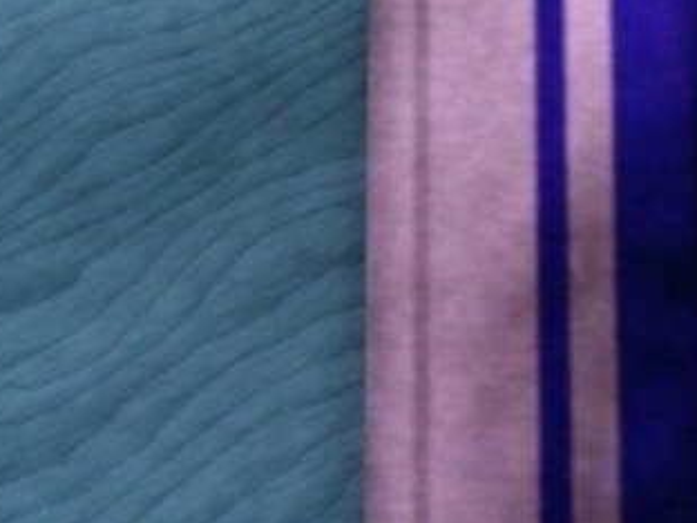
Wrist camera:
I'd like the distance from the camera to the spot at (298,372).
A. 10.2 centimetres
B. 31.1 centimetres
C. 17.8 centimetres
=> C. 17.8 centimetres
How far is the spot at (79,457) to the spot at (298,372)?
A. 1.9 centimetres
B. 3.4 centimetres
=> B. 3.4 centimetres
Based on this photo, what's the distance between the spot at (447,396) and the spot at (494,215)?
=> 2.6 centimetres
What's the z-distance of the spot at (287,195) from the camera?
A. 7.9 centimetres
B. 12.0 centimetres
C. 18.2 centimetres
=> C. 18.2 centimetres
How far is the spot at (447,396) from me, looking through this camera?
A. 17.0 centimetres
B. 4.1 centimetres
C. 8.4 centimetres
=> A. 17.0 centimetres
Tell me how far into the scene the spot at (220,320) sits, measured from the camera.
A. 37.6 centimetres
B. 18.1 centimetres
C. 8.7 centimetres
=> B. 18.1 centimetres
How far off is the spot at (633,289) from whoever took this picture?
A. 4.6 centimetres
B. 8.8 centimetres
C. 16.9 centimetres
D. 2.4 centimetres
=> C. 16.9 centimetres
